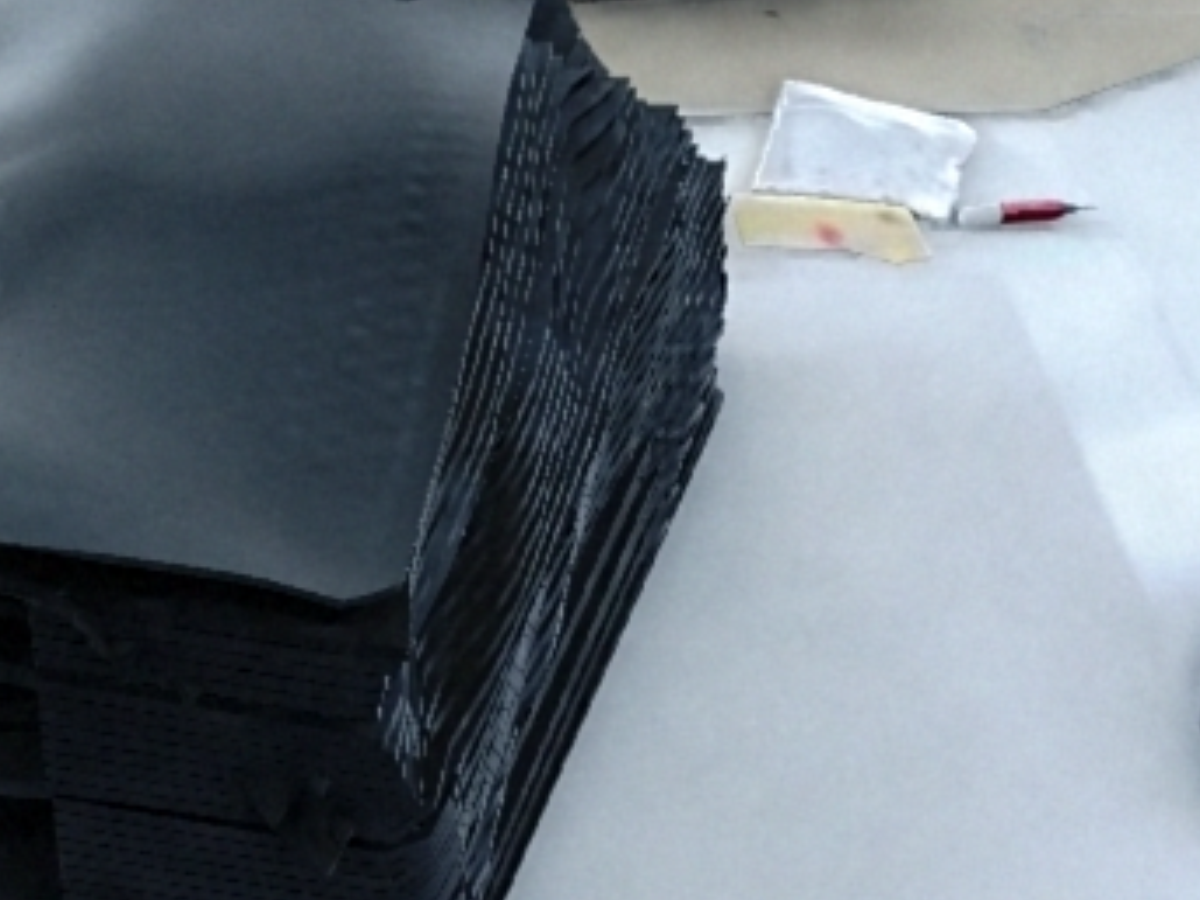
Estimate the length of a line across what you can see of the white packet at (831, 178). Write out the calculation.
Real span ≈ 9.1 cm
Edge pixels: (762, 161), (952, 210)
Span in the image = √((952 − 762)² + (210 − 161)²) = 196 px
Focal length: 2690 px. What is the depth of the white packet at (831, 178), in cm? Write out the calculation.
Depth = focal length × real span / span in the image = 2690 × 9.1 / 196 = 124.9 cm
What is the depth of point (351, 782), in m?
0.700
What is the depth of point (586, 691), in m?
0.908
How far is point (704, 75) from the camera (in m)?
1.291
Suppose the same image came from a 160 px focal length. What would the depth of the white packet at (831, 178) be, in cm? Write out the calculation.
Depth = focal length × real span / span in the image = 160 × 9.1 / 196 = 7.4 cm
